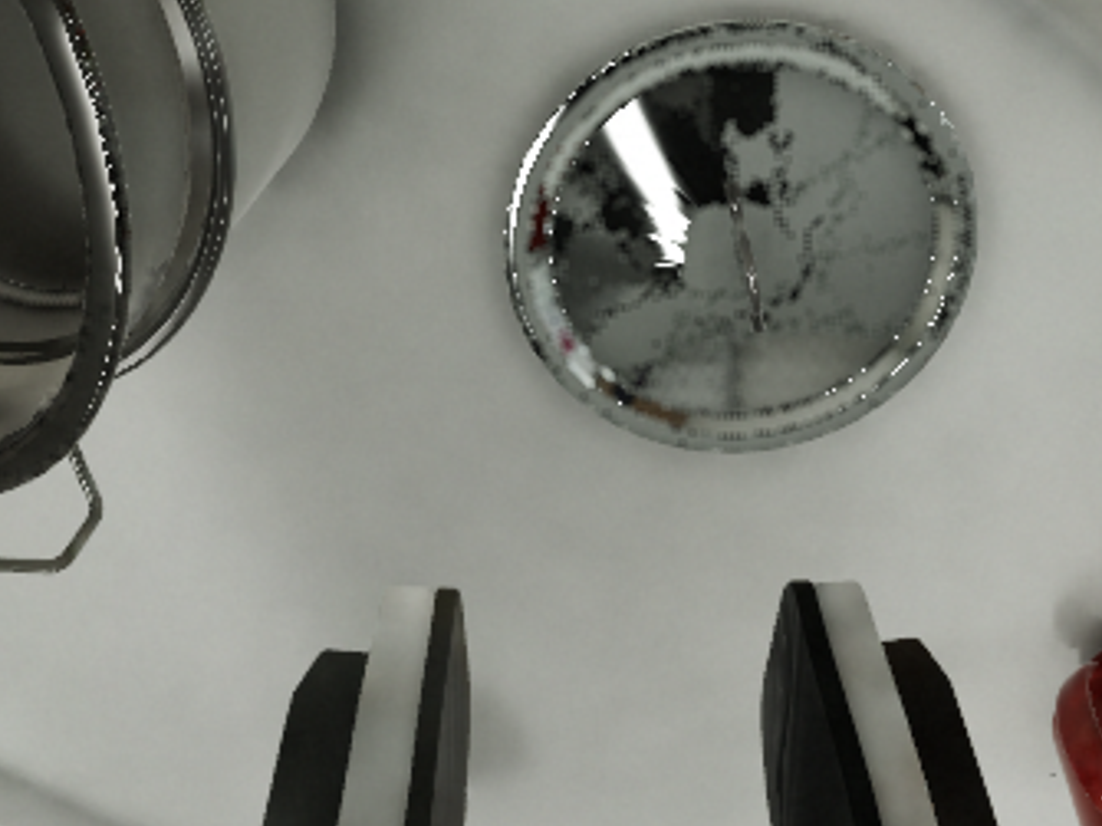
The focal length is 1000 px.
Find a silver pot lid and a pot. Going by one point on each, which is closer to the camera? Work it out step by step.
Silver pot lid: at (725, 287), depth: about 20.8 cm
Pot: at (268, 74), depth: about 14.8 cm
Comparison: 14.8 < 20.8
Answer: pot
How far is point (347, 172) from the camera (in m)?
0.203
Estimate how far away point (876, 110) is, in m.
0.189
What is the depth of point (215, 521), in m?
0.256
